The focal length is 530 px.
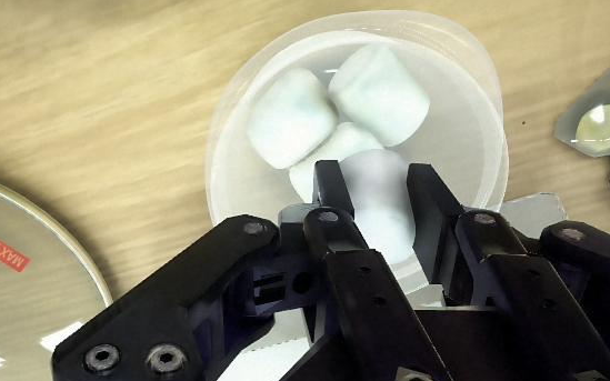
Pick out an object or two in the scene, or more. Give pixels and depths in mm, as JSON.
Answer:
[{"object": "marshmallow", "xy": [310, 108], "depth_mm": 186}]

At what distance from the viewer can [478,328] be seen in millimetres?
95

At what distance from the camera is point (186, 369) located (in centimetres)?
7.8

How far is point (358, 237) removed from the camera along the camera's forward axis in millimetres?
116

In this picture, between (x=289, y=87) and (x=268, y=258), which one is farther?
(x=289, y=87)

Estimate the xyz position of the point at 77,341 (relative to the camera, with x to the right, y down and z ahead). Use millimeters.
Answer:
(-36, 24, 81)

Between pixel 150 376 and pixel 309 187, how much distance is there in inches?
4.70

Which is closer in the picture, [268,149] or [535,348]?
[535,348]

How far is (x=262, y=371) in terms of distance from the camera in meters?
0.204

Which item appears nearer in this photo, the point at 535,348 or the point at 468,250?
the point at 535,348

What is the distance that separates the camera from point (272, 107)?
0.185m

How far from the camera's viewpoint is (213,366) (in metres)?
0.106

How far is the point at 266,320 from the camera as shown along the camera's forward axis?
12.3 centimetres

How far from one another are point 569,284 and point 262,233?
7.0 cm

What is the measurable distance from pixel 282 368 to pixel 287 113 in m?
0.098

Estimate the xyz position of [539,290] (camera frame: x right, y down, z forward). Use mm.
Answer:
(41, 17, 94)

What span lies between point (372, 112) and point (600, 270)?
0.304 ft

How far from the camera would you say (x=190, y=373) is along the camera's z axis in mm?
77
